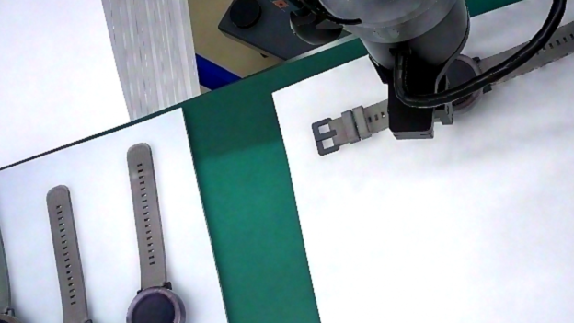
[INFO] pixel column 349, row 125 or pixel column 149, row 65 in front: pixel column 349, row 125
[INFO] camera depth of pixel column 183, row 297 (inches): 25.4
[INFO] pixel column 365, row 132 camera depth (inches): 24.6
